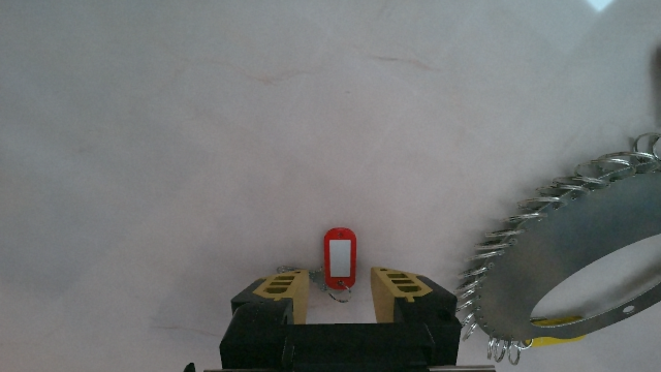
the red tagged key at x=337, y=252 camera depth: 18.2 cm
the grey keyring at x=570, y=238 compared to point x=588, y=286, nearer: The grey keyring at x=570, y=238
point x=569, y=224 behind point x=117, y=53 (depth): 2.9 cm
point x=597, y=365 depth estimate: 24.1 cm
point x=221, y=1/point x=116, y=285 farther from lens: Point x=116, y=285
